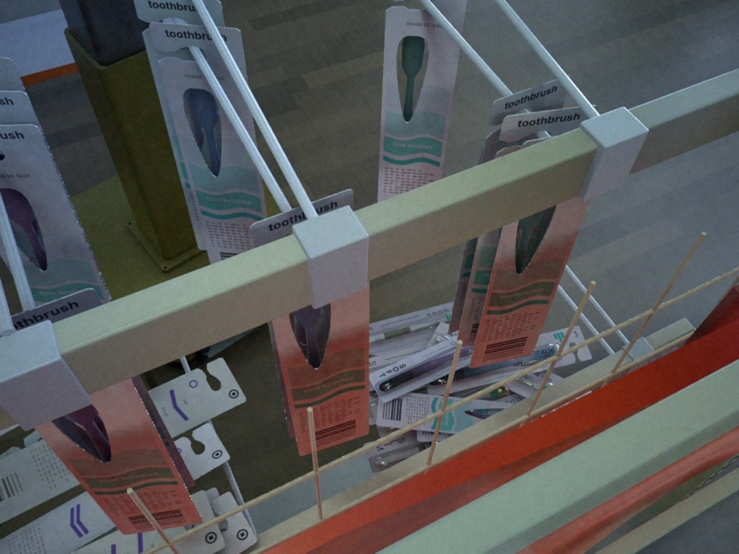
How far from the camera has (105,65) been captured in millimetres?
1124

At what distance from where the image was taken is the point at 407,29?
0.466m

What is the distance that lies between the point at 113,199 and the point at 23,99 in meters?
1.359

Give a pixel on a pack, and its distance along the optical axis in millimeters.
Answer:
(185, 404), 638 millimeters

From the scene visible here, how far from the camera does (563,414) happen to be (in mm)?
257

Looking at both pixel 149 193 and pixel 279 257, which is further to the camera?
pixel 149 193

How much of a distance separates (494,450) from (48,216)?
28.9 centimetres

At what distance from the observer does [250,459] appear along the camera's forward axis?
1568mm

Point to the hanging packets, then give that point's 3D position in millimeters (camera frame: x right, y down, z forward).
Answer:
[540,271], at (111, -4, 449)

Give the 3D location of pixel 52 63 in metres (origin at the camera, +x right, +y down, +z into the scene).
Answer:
(-0.988, -0.664, 2.153)

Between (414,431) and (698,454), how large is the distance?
0.439 meters

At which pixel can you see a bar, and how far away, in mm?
[178, 331], 270 mm

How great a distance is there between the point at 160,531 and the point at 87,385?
6.3 centimetres

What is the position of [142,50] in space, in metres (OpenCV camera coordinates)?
(-0.377, -0.377, 1.147)

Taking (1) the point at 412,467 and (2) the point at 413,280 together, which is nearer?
(1) the point at 412,467

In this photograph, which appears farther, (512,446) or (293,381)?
(293,381)

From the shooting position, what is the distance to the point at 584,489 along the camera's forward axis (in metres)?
0.216

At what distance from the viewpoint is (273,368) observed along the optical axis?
1703 mm

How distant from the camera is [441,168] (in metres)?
0.562

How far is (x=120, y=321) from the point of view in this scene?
25.6cm

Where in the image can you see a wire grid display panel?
(136, 499)
